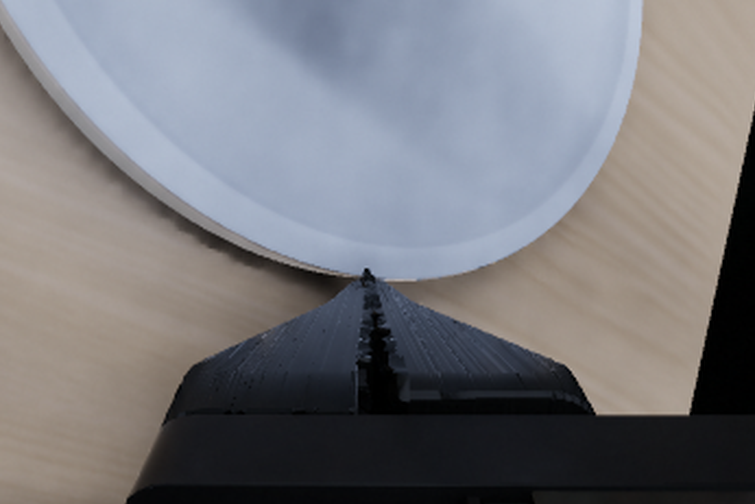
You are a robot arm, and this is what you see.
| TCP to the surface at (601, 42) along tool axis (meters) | 0.075 |
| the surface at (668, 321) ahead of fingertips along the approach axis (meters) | 0.066 |
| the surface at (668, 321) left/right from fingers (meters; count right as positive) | +0.122 |
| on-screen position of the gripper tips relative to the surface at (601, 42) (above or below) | below |
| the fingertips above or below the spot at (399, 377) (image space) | above |
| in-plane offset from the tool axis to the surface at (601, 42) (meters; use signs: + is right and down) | (+0.081, -0.057) |
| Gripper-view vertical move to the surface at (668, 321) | down |
